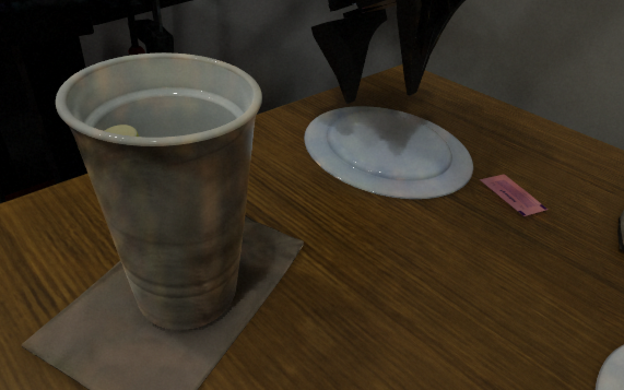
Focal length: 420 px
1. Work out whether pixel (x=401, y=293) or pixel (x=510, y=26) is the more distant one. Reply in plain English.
Of pixel (x=401, y=293) and pixel (x=510, y=26), the one sitting further away is pixel (x=510, y=26).
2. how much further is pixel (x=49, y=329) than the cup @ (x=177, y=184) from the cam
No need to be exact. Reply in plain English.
Relative to the camera, pixel (x=49, y=329) is deeper than the cup @ (x=177, y=184) by 7cm.
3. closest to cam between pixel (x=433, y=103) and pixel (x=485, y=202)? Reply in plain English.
Of pixel (x=433, y=103) and pixel (x=485, y=202), the camera is closer to pixel (x=485, y=202).
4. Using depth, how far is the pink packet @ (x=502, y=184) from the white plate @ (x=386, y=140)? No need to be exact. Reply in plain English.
The segment joining the pink packet @ (x=502, y=184) and the white plate @ (x=386, y=140) has a length of 13cm.
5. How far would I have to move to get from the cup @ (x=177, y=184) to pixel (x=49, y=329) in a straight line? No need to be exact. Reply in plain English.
The actual distance between the cup @ (x=177, y=184) and pixel (x=49, y=329) is close to 15cm.
